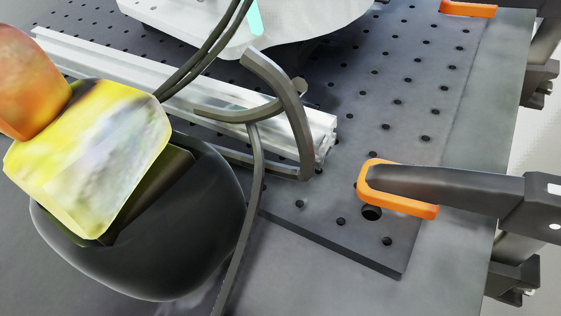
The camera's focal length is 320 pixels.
the clamp near 518,213 depth: 14 cm
sensor-to-spot at pixel 10,236 distance: 21 cm
estimated depth of the spot at pixel 342,226: 17 cm
the spot at pixel 370,15 depth beyond the spot at pixel 399,71: 5 cm
larger camera distance the spot at pixel 374,274 or the spot at pixel 132,89: the spot at pixel 374,274
the spot at pixel 370,15 ↔ the clamp near 518,213 distance: 22 cm
measured depth of the spot at pixel 173,31: 24 cm
measured distance the spot at pixel 132,89 to the spot at pixel 173,31: 13 cm
